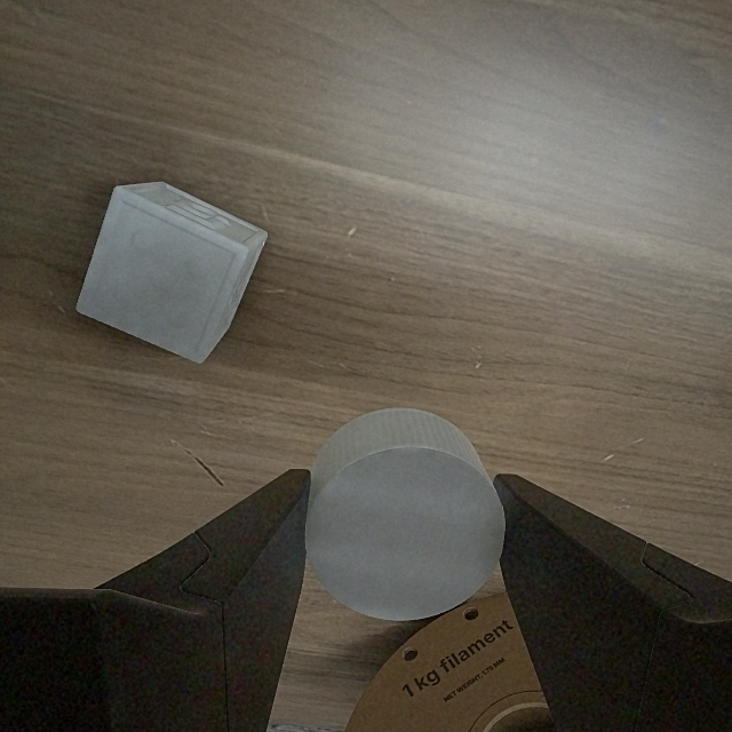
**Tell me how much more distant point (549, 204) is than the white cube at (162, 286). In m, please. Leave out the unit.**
0.043

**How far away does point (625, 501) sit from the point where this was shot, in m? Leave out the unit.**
0.315

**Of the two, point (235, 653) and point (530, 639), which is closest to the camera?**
point (235, 653)

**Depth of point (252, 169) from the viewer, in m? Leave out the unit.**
0.249

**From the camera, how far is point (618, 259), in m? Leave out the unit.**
0.266

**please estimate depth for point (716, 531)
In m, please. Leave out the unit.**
0.323

